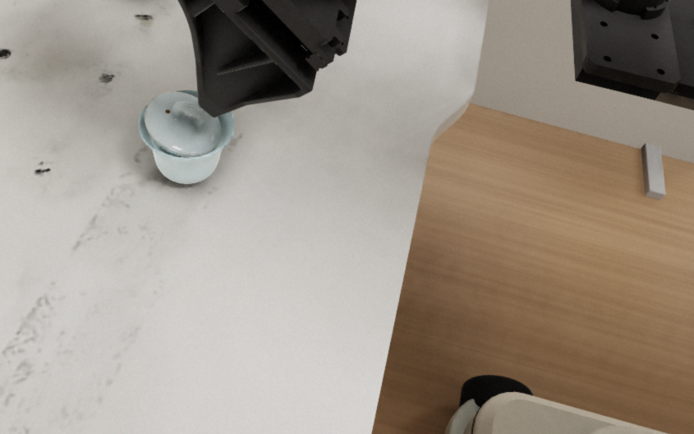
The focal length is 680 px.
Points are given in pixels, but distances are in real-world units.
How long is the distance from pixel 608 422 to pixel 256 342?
0.793 meters

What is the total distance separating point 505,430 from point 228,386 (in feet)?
2.310

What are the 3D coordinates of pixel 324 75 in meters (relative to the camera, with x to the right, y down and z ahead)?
(-0.017, -0.108, 0.513)

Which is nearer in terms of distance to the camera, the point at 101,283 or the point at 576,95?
the point at 101,283

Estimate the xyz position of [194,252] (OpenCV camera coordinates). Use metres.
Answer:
(-0.091, 0.021, 0.407)

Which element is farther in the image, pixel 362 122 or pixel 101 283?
pixel 362 122

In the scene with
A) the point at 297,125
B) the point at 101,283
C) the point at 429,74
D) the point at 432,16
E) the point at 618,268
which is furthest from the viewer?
the point at 618,268

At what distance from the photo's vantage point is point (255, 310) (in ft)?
1.285

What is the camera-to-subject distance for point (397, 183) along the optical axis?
1.518 feet

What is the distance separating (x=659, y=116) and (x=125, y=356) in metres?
1.467

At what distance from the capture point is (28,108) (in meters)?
0.450

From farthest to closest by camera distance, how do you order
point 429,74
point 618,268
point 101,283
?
1. point 618,268
2. point 429,74
3. point 101,283

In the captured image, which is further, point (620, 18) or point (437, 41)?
point (437, 41)

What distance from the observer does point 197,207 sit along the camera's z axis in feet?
1.398

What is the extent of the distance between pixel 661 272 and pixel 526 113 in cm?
47.4

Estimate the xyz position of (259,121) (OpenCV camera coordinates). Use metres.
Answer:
(-0.061, -0.067, 0.476)

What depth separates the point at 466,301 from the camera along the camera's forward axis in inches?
51.17

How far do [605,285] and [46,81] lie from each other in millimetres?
1189

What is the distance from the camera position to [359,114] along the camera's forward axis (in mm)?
495

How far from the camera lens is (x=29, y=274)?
1.256 feet

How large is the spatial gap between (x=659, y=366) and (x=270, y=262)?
1.113 m

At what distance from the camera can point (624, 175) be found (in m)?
1.562

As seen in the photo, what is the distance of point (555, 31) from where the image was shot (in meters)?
1.415
